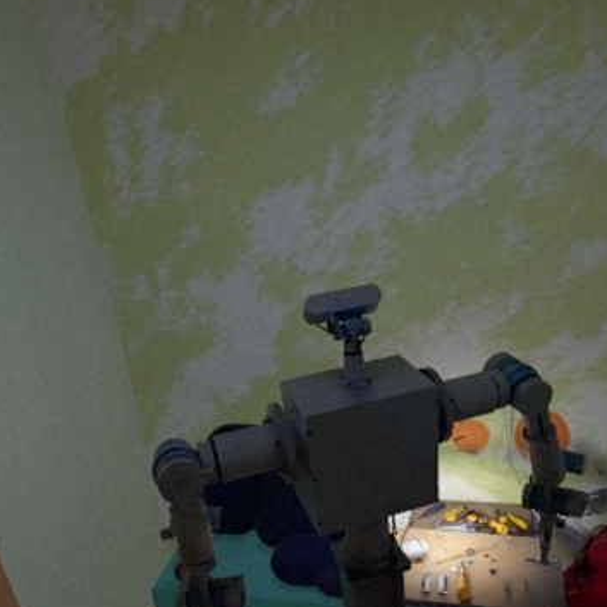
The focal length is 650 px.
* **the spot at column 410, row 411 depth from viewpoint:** 1.24 m
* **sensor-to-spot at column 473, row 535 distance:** 2.08 m
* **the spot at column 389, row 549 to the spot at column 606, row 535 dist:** 1.05 m
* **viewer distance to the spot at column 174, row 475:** 1.15 m
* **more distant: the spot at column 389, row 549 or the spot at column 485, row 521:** the spot at column 485, row 521
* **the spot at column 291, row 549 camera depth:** 1.95 m
